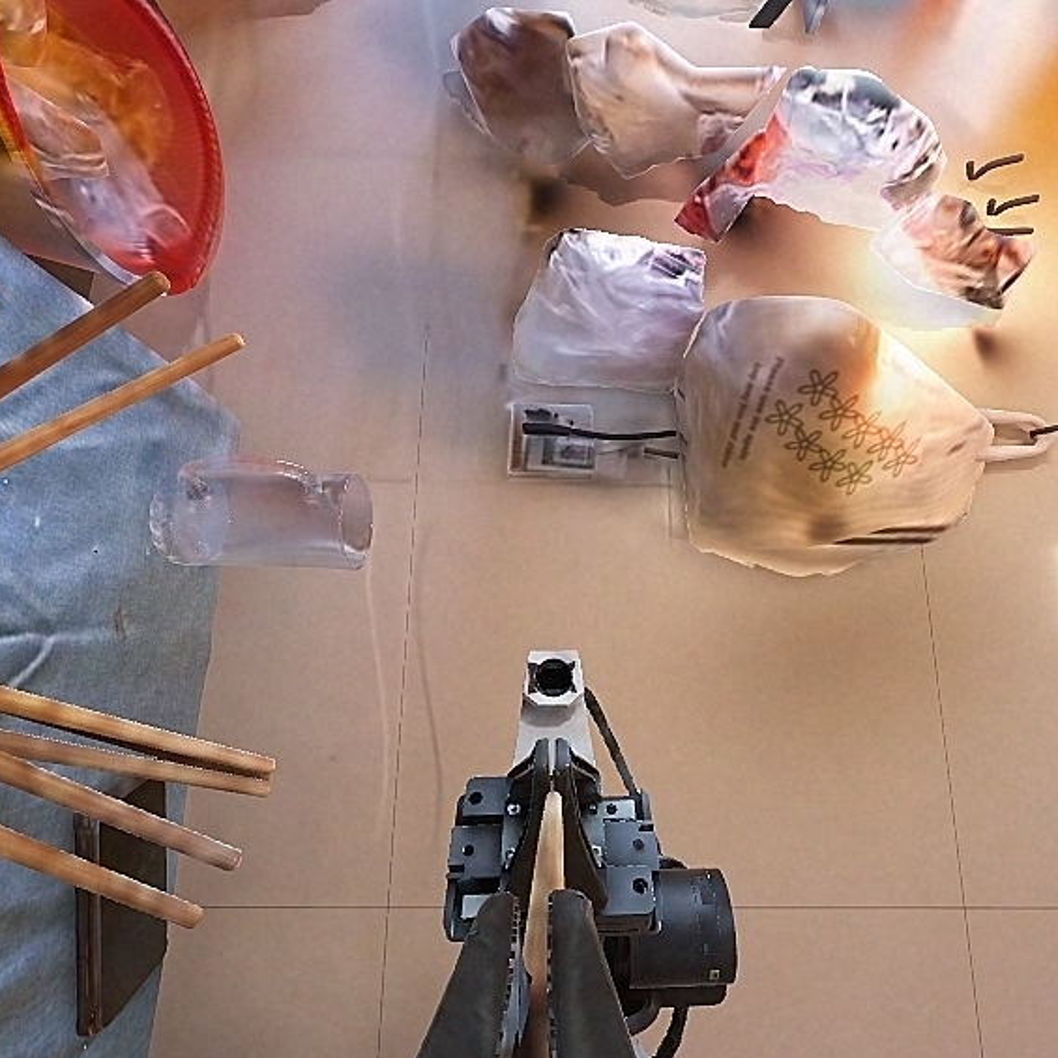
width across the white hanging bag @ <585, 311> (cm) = 19.6
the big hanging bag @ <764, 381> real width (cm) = 36.5
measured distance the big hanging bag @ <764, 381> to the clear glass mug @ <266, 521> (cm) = 45.0
